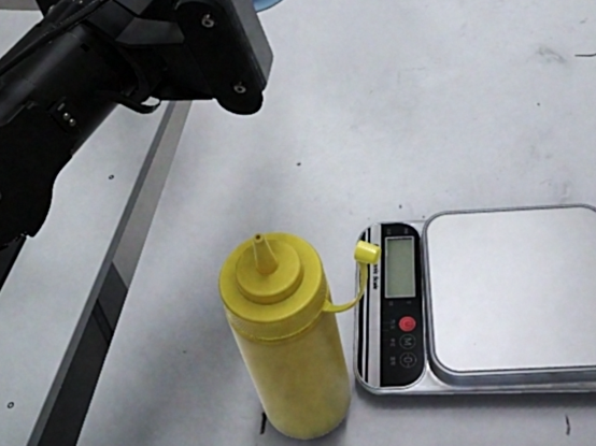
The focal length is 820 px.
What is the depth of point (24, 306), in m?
0.672
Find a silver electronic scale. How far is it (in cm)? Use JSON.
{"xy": [470, 321], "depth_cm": 58.2}
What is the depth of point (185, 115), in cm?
185.7
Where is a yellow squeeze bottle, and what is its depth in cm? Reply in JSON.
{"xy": [303, 404], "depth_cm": 53.2}
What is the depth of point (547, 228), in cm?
62.9
